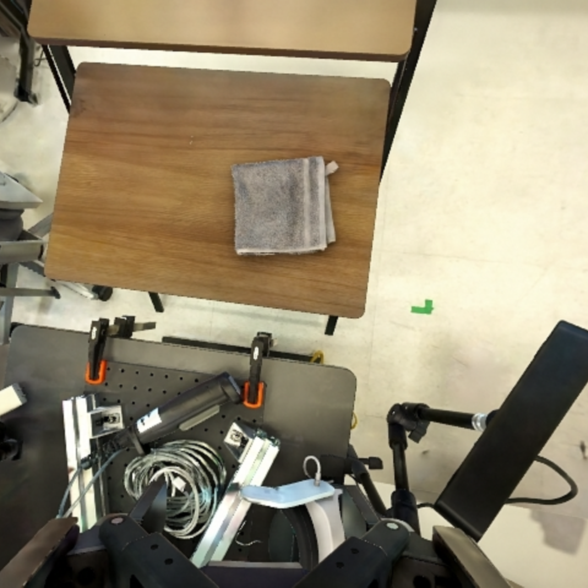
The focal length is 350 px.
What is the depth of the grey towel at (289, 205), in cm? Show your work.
Actual size ~ 17.6 cm
Endpoints: (235, 208), (330, 204)
Size in pixels = sqrt((330 - 235)**2 + (208 - 204)**2) = 95 px
Distance from the camera = focal length * actual size / size in pixels = 350 * 17.6 / 95 = 64.8 cm
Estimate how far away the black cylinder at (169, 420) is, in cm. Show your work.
Actual size ~ 25.9 cm
Endpoints: (83, 468), (236, 384)
Size in pixels = sqrt((236 - 83)**2 + (468 - 384)**2) = 175 px
Distance from the camera = focal length * actual size / size in pixels = 350 * 25.9 / 175 = 51.8 cm
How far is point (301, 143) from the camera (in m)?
0.67
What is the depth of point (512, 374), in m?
1.26
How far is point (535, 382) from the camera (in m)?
0.26
